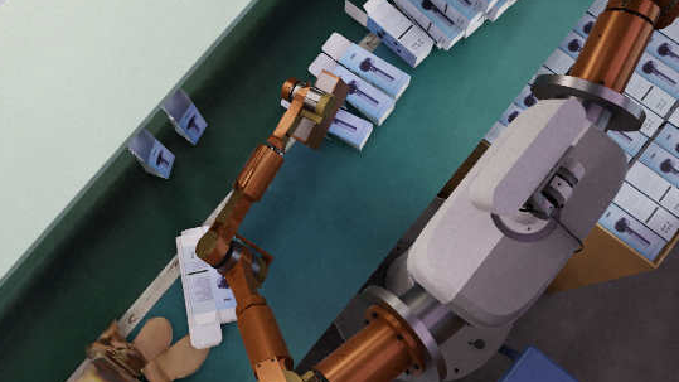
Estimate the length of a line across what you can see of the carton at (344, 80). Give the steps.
Physical span ~ 23.0 cm
Opposite edges: (316, 58), (387, 114)
Span in pixels = sqrt((387 - 316)**2 + (114 - 58)**2) = 90 px
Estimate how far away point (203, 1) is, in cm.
104.0
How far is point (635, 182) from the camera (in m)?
1.50
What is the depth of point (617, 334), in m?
2.09
